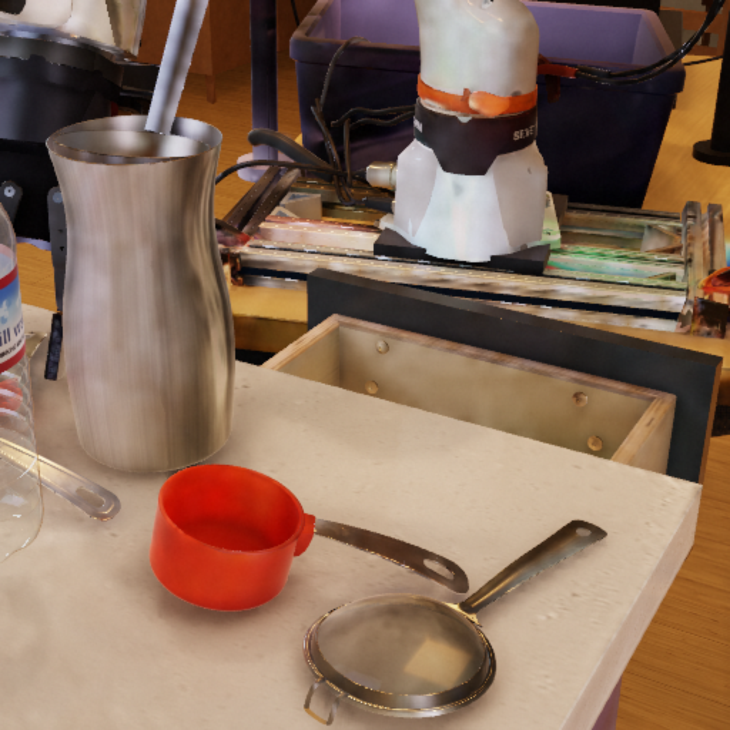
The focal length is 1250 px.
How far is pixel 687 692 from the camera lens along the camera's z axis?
182.8cm

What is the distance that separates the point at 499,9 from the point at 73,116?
58.5 cm

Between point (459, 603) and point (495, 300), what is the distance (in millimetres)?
709

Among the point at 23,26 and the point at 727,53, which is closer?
the point at 23,26

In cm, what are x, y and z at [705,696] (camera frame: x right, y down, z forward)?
(49.7, 48.4, 182.0)

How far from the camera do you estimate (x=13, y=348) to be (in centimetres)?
50.9

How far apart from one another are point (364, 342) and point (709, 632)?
4.036ft

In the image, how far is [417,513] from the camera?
1.931 feet

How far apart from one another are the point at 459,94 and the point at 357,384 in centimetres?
34.2

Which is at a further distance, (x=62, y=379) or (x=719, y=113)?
(x=719, y=113)

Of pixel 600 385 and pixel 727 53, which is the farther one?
pixel 727 53

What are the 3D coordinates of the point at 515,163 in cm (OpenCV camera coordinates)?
(14.3, -19.2, 118.8)

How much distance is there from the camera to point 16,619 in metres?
0.52

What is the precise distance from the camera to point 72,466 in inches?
24.53

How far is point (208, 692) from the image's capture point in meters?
0.48

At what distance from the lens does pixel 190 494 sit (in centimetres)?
54.5

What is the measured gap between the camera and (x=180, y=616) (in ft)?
1.70
